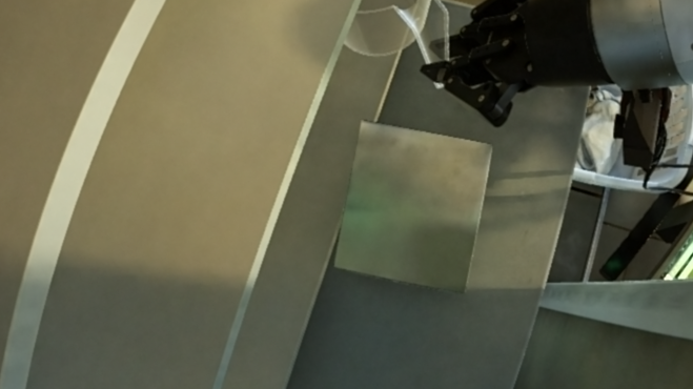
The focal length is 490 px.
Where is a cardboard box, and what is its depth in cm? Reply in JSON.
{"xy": [404, 206], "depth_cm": 37.4}
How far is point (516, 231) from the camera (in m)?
0.474
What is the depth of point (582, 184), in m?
1.283
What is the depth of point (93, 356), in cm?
28.0
